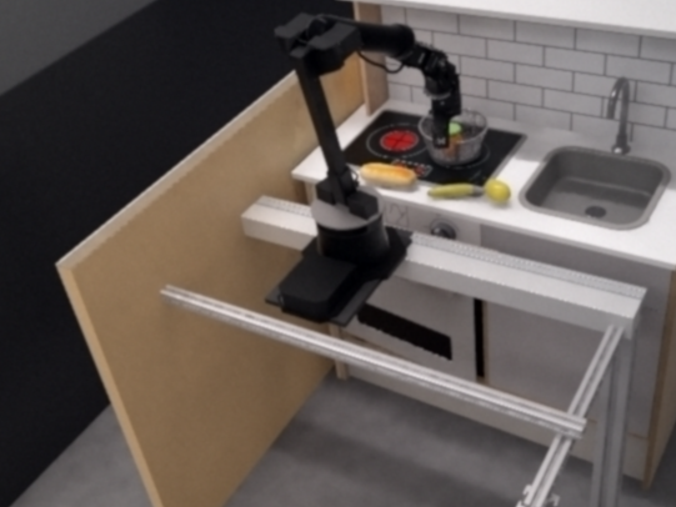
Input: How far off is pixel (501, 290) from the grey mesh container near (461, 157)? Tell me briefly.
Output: Approximately 0.33 m.
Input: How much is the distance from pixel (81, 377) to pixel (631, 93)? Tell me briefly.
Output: About 1.19 m.
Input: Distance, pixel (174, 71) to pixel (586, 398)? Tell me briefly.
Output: Somewhere around 1.13 m.
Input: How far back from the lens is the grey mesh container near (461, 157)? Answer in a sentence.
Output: It's roughly 1.52 m from the lens.
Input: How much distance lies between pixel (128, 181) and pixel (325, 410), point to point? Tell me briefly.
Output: About 0.62 m.
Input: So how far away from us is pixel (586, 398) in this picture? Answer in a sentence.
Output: It's 1.11 m away.
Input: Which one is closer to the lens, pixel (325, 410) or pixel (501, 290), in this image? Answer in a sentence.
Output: That's pixel (501, 290).
